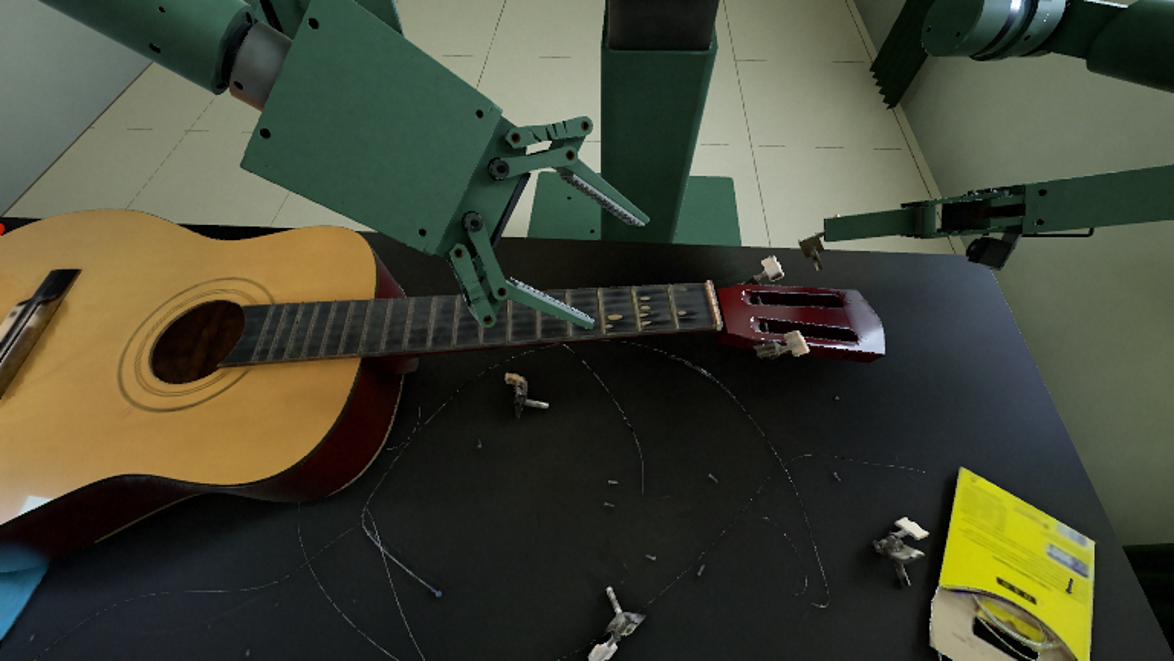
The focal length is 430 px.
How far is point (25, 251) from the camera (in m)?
0.45
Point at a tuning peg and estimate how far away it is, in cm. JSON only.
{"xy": [891, 542], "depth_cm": 36.0}
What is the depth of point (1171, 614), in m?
0.82
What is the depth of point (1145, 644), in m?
0.34
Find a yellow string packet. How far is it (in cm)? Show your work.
Position in the image: (1028, 556)
Opposite edges: (943, 563), (1094, 571)
Size in the image = √((1094 − 943)² + (571 − 563)²) = 151 px
True size ≈ 12.0 cm
Distance = focal length × true size ÷ size in the image = 430 × 12.0 ÷ 151 = 34.2 cm
